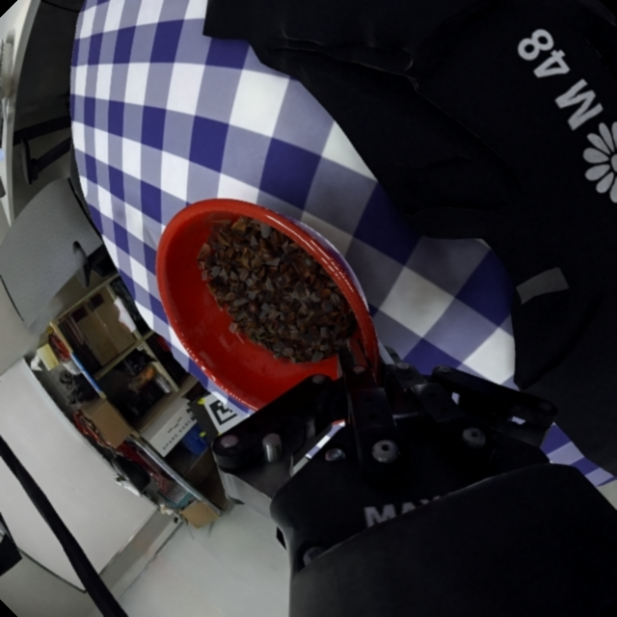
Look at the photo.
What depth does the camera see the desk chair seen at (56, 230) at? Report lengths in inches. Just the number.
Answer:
34.3
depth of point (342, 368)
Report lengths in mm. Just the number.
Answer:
137
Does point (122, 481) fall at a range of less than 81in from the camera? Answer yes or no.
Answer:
yes
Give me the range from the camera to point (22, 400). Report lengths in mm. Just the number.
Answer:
953
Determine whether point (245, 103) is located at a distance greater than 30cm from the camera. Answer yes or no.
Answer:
no
